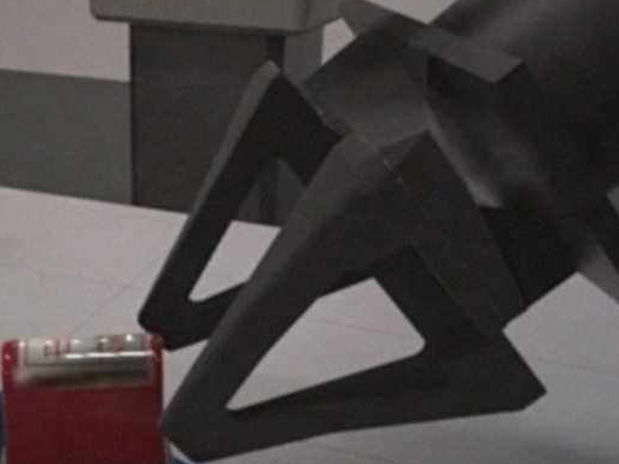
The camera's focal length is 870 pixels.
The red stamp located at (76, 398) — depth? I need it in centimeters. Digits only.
20.0
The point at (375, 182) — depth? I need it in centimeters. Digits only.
16.0
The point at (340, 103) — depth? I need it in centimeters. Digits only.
19.4
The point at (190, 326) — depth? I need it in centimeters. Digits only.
24.0
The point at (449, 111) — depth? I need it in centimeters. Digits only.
20.7
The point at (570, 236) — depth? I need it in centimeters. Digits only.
18.8
